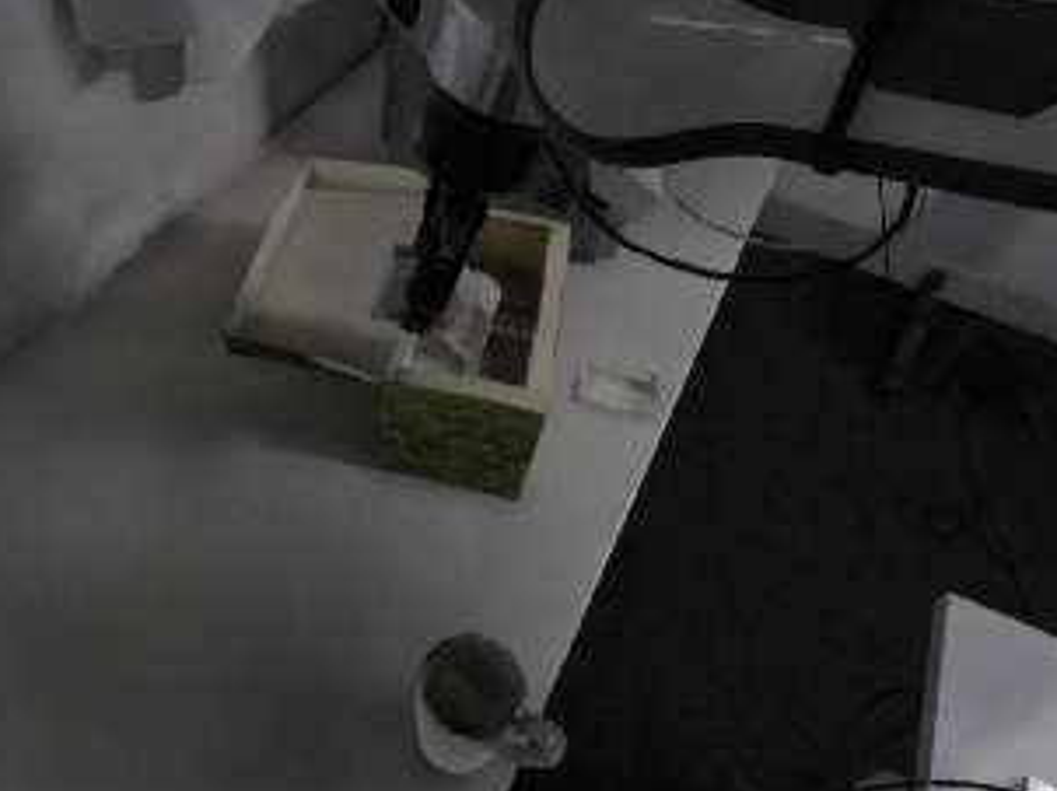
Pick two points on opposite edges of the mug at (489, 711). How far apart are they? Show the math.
True span ≈ 7.6 cm
Edges: (484, 637), (493, 758)
Span in the image = √((493 - 484)² + (758 - 637)²) = 121 px
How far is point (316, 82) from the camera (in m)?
1.129
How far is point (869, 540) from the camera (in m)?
1.862
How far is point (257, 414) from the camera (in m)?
0.810
